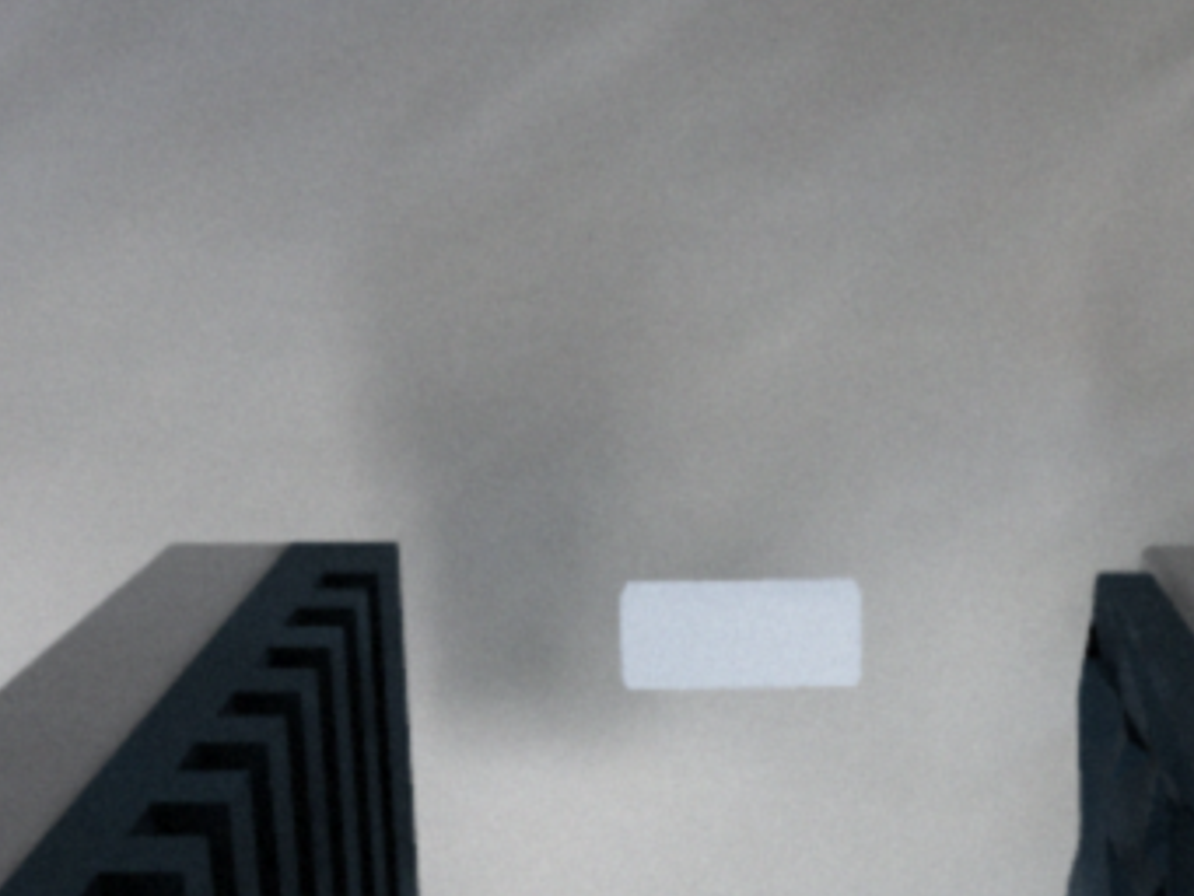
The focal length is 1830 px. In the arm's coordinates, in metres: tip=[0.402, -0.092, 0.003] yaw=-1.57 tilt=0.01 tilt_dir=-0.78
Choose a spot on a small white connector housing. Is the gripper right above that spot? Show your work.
Small white connector housing: pixel (677, 621)
Going straight down, the gripper lands at: (733, 671)
Offset right in the picture ≈ -0.002 m
Offset up in the picture ≈ 0.002 m
Picture right, in the arm's axes = (cos(yaw), sin(yaw)) = (cos(-1.57), sin(-1.57)) = (0.001, -1.000)
Picture up, in the arm's axes = (-sin(yaw), cos(yaw)) = (1.000, 0.001)
Move = offset right * picture right + offset up * picture up = -0.002 * (0.001, -1.000) + 0.002 * (1.000, 0.001) = (0.002, 0.002) m
Target = tip + move = (0.402, -0.092) + (0.002, 0.002) = (0.404, -0.090) m
Distance to move = sqrt(0.002^2 + 0.002^2) = 0.003 m
Lined up (within 0.02 m)? 0.003 < 0.02, so yes
